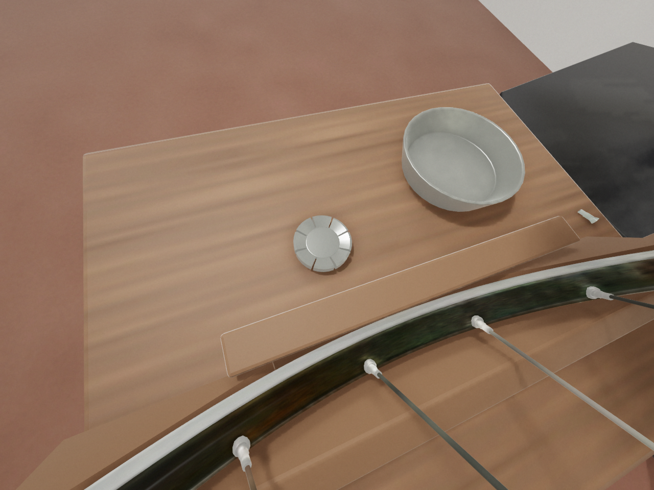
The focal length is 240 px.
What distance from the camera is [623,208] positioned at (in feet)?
1.24

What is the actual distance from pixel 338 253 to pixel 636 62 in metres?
0.92

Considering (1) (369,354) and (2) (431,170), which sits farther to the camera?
(2) (431,170)

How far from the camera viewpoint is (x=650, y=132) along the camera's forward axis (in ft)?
1.51

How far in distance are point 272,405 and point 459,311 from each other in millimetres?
111

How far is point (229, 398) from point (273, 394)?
0.072 feet

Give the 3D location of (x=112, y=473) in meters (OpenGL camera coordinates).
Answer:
(-0.079, -0.085, -0.089)

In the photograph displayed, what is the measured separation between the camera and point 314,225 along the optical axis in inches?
7.01

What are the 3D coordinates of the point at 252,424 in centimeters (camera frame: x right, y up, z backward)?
(-3.2, -7.6, -10.2)

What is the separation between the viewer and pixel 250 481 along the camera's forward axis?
0.08 metres

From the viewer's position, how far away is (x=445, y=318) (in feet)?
0.45

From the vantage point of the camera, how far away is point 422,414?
0.08 m

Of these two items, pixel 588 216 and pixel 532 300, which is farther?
pixel 588 216

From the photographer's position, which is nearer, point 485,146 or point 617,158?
point 485,146

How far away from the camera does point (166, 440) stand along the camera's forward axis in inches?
3.87

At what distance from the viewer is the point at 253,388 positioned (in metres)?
0.12
